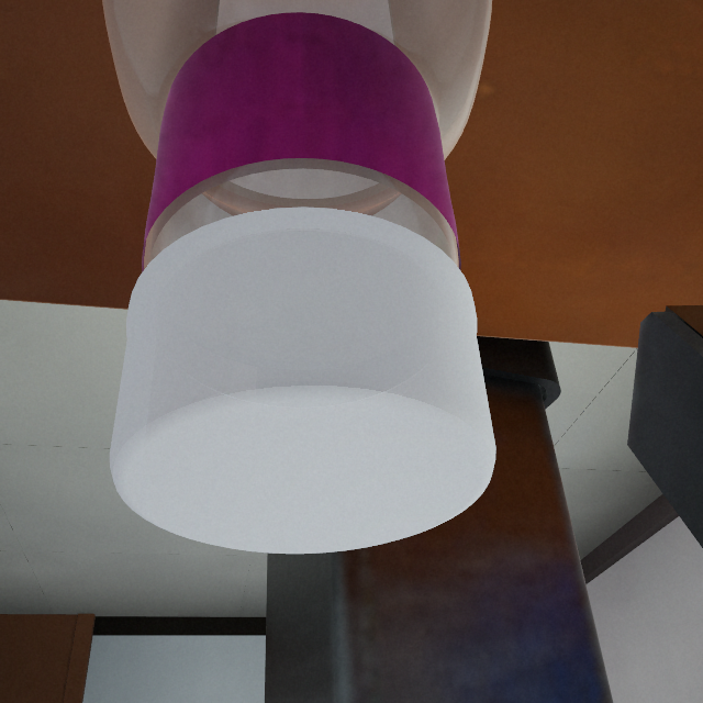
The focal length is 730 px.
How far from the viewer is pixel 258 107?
8.1cm

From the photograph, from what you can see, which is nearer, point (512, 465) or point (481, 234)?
point (481, 234)

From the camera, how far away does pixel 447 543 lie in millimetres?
359

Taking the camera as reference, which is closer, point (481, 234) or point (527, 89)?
point (527, 89)

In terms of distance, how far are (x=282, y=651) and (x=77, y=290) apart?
0.217 m

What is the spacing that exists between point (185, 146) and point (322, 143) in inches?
0.68

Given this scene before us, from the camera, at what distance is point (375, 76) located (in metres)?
0.088

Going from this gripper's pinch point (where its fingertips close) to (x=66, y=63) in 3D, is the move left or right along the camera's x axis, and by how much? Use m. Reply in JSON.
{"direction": "left", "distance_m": 0.096}

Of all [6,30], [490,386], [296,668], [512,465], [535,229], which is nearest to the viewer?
[6,30]

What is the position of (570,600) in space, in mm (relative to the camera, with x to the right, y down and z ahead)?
(110, 125, 366)

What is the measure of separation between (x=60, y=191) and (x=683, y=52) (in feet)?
0.811

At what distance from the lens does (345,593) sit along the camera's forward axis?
332 millimetres

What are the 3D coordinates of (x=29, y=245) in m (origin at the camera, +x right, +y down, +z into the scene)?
(-0.144, -0.047, 0.328)

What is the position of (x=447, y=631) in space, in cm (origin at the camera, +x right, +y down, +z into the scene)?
(4.4, 12.7, 33.3)

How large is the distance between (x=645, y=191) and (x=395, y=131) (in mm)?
269

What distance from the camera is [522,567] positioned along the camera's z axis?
36.7 cm

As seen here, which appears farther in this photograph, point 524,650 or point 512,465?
point 512,465

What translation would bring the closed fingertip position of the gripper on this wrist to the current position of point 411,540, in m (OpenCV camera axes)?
(0.033, 0.088, 0.273)

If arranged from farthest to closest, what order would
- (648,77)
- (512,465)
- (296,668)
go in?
(512,465)
(296,668)
(648,77)

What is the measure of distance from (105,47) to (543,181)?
180 mm

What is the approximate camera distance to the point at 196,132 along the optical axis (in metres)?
0.083

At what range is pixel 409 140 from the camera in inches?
3.33

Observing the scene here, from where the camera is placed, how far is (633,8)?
250 millimetres

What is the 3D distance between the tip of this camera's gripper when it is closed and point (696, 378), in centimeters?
3.8

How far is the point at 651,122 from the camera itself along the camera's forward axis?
289 mm

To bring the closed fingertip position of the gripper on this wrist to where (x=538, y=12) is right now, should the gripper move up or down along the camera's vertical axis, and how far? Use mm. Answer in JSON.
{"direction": "up", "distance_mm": 119}
